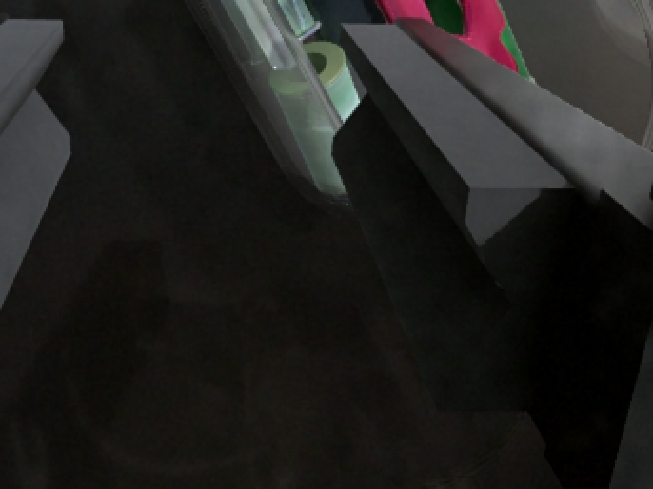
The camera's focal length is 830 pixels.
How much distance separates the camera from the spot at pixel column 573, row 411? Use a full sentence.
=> In this image, the depth of the spot at pixel column 573, row 411 is roughly 61 millimeters.
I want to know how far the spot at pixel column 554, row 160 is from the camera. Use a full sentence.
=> The camera is separated from the spot at pixel column 554, row 160 by 64 millimeters.
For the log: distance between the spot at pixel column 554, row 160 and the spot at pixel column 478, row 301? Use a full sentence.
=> distance from the spot at pixel column 554, row 160 to the spot at pixel column 478, row 301 is roughly 13 millimeters
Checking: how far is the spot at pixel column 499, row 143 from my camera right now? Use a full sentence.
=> The scene depth at the spot at pixel column 499, row 143 is 69 millimeters.
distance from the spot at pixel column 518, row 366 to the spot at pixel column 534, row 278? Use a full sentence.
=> The distance from the spot at pixel column 518, row 366 to the spot at pixel column 534, row 278 is 8 millimeters.
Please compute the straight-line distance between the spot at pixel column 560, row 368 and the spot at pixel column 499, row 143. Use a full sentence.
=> Between the spot at pixel column 560, row 368 and the spot at pixel column 499, row 143, the distance is 18 millimeters.
